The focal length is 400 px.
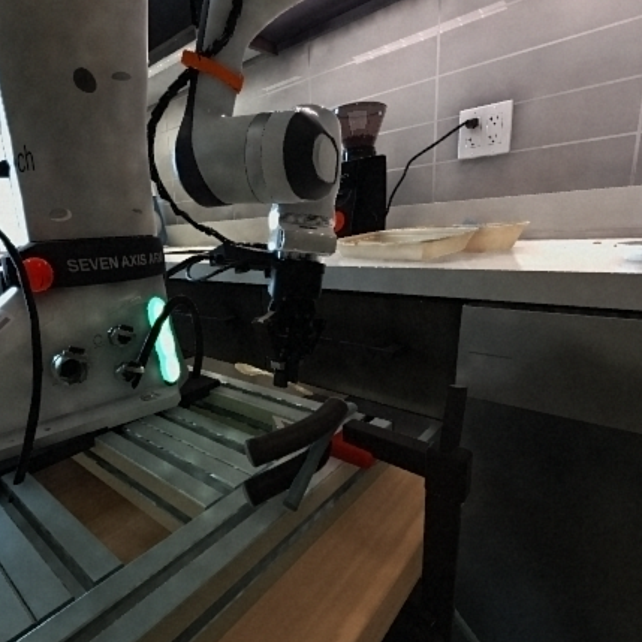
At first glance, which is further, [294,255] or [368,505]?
[294,255]

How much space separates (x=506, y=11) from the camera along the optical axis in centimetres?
97.5

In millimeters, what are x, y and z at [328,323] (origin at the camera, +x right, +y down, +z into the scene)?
(6, 5, 693)

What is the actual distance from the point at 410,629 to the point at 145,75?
0.43 metres

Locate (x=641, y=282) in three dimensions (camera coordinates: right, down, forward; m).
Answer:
(0.308, -0.038, 0.442)

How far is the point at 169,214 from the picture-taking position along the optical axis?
1.86 meters

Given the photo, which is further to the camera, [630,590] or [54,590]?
[630,590]

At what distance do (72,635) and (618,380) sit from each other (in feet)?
1.68

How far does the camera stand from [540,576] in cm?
55.3

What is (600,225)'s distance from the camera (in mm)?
947

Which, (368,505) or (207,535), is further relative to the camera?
(368,505)

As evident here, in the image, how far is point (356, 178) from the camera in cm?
99.8

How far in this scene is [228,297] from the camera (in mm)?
832

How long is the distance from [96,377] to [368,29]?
1244 mm

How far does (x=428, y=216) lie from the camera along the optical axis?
1150mm

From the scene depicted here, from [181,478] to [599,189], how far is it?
3.384ft

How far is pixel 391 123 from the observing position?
117.3 centimetres
